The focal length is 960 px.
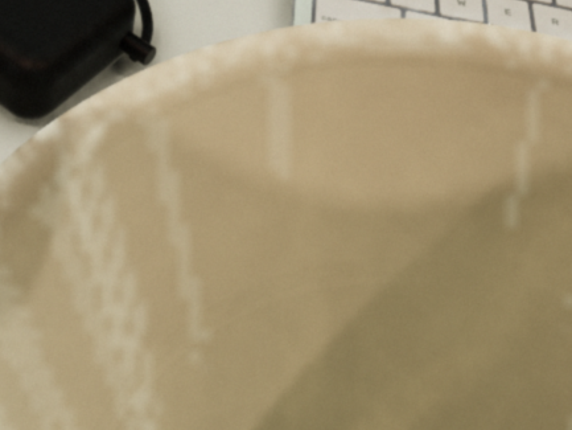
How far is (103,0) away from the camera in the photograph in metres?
0.294

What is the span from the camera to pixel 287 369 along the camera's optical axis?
0.121 m

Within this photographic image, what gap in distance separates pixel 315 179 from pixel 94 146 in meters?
0.027

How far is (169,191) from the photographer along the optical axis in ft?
0.314

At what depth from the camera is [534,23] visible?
0.355 metres

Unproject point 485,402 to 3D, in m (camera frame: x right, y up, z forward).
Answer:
(0.025, -0.024, 0.123)

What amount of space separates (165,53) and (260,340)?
0.726ft

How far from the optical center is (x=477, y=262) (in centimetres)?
11.0

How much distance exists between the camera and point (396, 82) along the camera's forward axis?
0.321ft

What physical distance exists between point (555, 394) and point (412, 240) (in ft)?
0.086

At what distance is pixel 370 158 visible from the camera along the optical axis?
10.3 centimetres

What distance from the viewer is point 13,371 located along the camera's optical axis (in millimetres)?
82

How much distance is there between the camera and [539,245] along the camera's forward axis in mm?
105

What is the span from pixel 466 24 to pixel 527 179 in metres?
0.018

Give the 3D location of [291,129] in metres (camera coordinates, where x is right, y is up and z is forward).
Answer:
(0.001, 0.009, 0.099)

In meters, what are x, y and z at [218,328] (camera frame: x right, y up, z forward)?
(-0.008, -0.013, 0.110)
